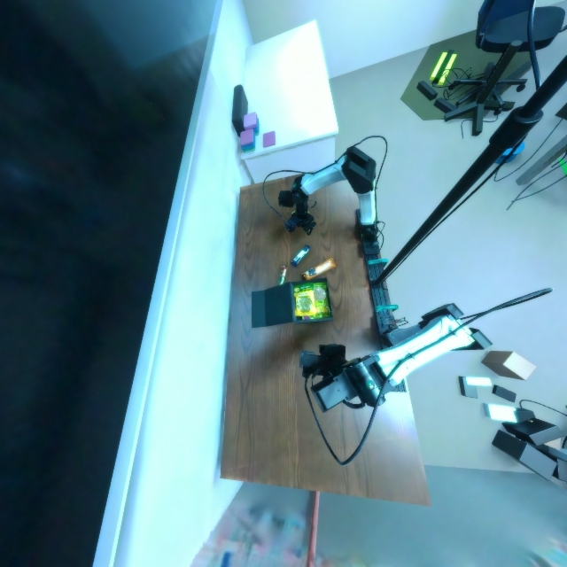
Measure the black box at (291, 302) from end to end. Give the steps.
True size ≈ 42.3 cm
Edges: (251, 306), (330, 299)
Size in the image = √((330 − 251)² + (306 − 299)²) = 79 px
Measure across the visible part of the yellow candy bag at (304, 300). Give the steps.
True size ≈ 15.6 cm
Edges: (303, 284), (305, 315)
Size in the image = √((305 − 303)² + (315 − 284)²) = 31 px
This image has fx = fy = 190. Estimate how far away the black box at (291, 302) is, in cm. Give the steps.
Distance = focal length × true size ÷ size in the image = 190 × 42.3 ÷ 79 = 101.7 cm
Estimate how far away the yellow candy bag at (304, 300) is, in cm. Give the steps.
Distance = focal length × true size ÷ size in the image = 190 × 15.6 ÷ 31 = 95.6 cm
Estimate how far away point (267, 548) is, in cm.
73.9
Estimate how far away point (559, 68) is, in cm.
19.6
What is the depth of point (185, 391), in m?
0.754
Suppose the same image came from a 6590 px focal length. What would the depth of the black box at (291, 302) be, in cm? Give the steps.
Distance = focal length × true size ÷ size in the image = 6590 × 42.3 ÷ 79 = 3528.6 cm
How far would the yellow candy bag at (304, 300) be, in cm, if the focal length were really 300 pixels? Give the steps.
Distance = focal length × true size ÷ size in the image = 300 × 15.6 ÷ 31 = 151.0 cm
